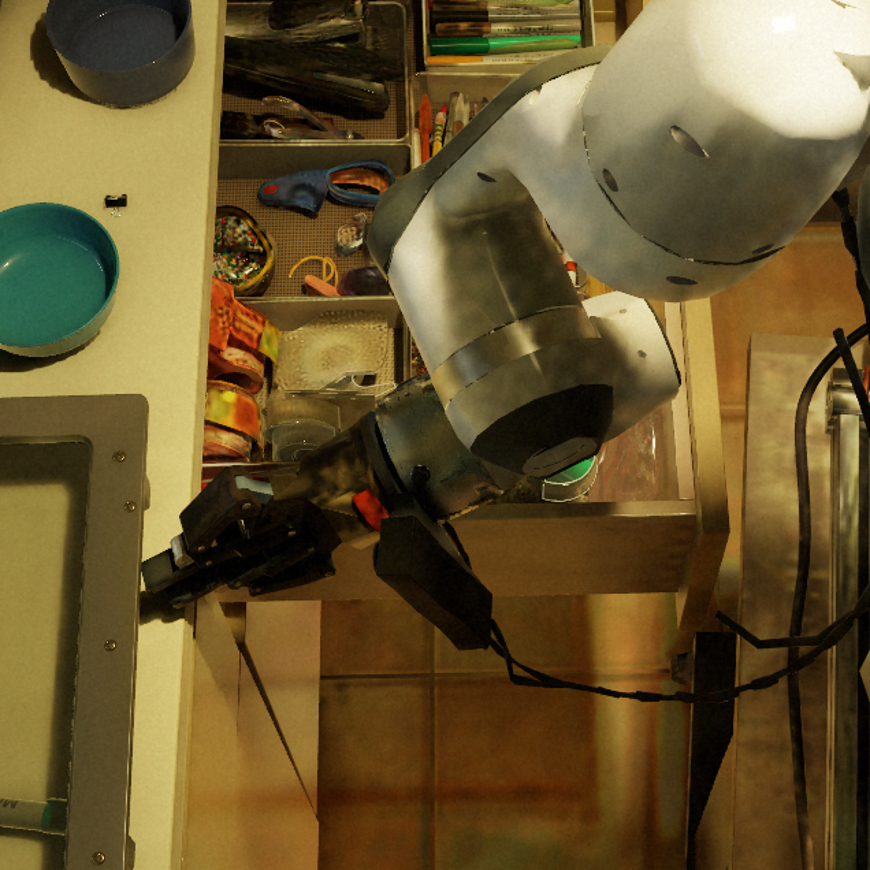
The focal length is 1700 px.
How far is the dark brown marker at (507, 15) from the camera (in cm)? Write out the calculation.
Real span: about 13.4 cm
Edge pixels: (431, 17), (579, 14)
Span in pixels = sqrt((579 - 431)^2 + (17 - 14)^2) = 148 px
Distance = focal length * real span / span in pixels = 1700 * 13.4 / 148 = 153.9 cm
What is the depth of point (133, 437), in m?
1.09
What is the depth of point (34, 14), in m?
1.32
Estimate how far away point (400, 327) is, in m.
1.44
